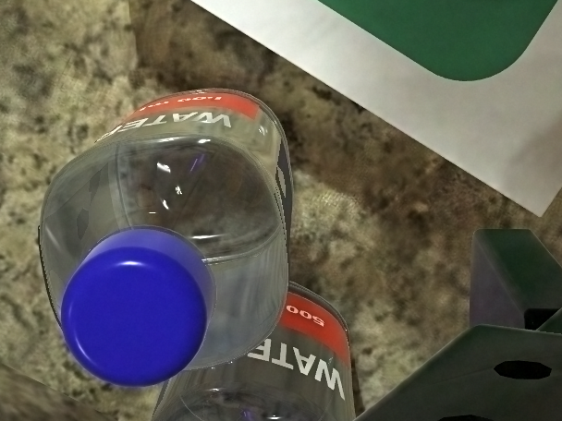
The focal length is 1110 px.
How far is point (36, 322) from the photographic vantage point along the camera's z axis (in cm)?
41.8

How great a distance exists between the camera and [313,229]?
0.41 m

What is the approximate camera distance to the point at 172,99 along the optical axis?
1.208ft

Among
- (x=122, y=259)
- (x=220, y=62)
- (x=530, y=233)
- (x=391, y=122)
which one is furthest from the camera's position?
(x=220, y=62)

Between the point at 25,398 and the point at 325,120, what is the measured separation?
0.15 metres

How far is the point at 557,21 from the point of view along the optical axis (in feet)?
1.07

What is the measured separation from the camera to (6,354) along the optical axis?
1.381ft

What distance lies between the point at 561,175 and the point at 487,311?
0.750ft

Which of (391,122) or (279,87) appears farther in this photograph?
(279,87)

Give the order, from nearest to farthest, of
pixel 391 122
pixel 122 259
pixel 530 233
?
pixel 530 233 < pixel 122 259 < pixel 391 122

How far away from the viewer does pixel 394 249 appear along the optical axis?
409 mm

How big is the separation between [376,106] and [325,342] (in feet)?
0.26

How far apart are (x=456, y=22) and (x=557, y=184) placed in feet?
0.19

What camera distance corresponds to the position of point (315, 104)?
0.40 m

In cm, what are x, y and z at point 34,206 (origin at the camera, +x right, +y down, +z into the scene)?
(-9.0, -0.2, 40.9)

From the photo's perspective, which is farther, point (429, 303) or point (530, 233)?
point (429, 303)

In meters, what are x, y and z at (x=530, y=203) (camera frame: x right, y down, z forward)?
(0.076, -0.002, 0.337)

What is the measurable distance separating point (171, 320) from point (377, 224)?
0.19 m

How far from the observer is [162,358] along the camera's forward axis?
231mm

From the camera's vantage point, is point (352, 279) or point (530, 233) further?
point (352, 279)

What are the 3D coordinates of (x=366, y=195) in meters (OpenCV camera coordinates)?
(0.031, -0.006, 0.405)

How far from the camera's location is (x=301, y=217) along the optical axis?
40.7cm

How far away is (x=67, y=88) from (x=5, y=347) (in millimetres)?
101
